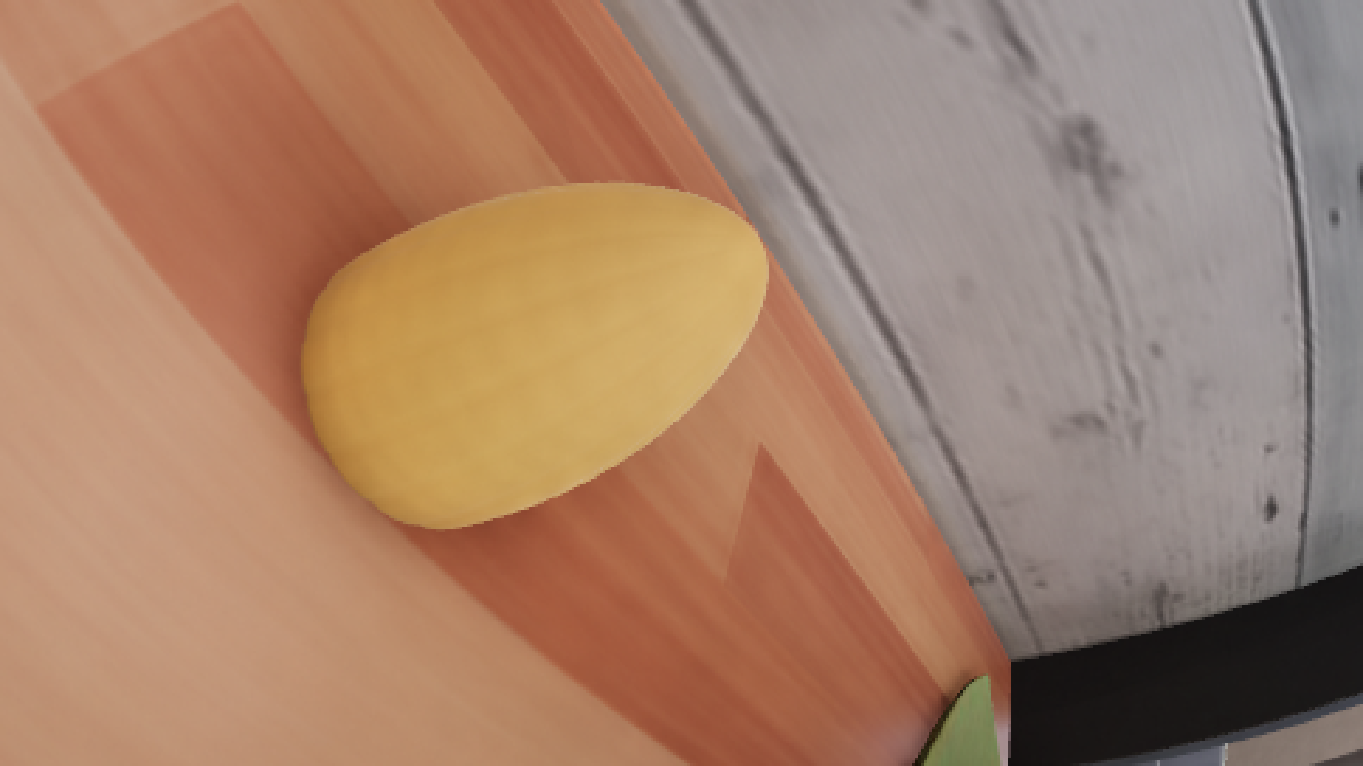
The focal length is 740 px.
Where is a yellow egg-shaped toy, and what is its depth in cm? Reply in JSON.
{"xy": [542, 294], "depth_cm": 5.5}
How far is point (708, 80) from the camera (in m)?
0.15
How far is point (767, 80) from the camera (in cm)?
14.6
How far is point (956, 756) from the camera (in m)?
0.17
